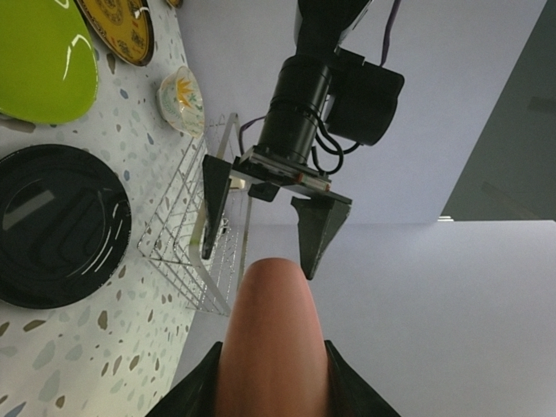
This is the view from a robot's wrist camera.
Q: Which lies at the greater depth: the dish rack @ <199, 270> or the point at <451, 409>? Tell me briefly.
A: It would be the point at <451, 409>.
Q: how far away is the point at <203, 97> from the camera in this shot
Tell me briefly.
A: 58.5 cm.
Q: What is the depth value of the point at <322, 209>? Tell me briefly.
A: It's 20.9 cm away.
